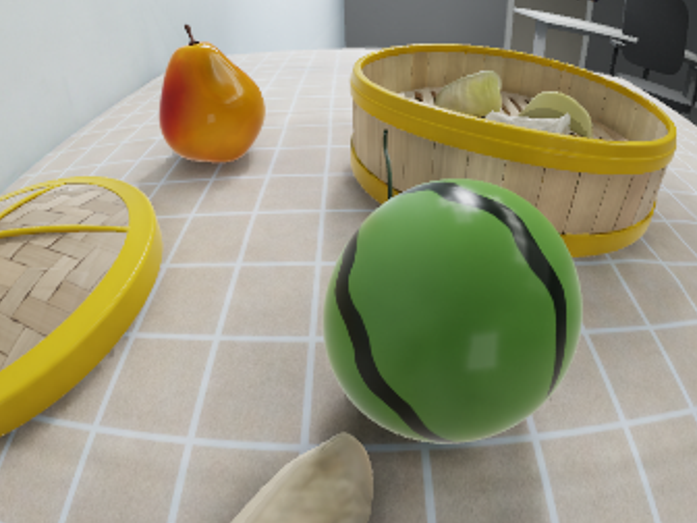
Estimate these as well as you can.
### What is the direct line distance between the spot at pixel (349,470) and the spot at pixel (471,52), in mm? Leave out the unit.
345

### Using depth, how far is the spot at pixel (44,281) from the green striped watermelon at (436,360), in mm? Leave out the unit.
167

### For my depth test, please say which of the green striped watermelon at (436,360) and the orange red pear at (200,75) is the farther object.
orange red pear

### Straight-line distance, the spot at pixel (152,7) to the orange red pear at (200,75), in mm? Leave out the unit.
437

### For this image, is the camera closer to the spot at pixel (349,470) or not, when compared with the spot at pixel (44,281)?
Yes

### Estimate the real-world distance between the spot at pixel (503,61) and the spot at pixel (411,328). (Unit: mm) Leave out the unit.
330

